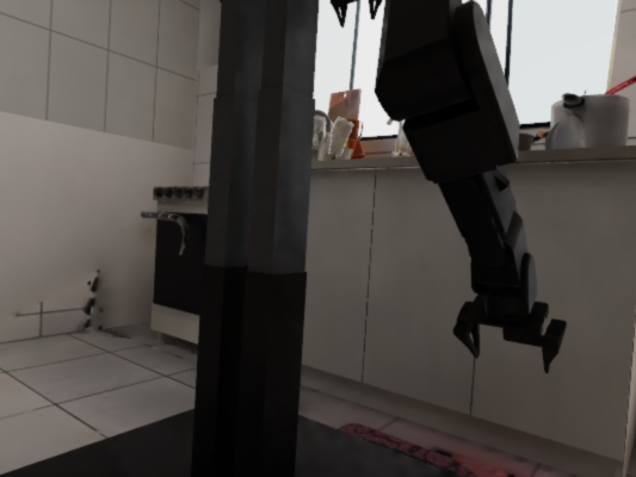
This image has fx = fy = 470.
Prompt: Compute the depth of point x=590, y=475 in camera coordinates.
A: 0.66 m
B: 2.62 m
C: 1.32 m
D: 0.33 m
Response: C: 1.32 m

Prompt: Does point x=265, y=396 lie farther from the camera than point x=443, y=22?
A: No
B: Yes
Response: B: Yes

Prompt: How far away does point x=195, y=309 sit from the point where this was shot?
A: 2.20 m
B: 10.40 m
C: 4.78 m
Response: A: 2.20 m

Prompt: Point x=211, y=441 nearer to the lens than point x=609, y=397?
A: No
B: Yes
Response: B: Yes

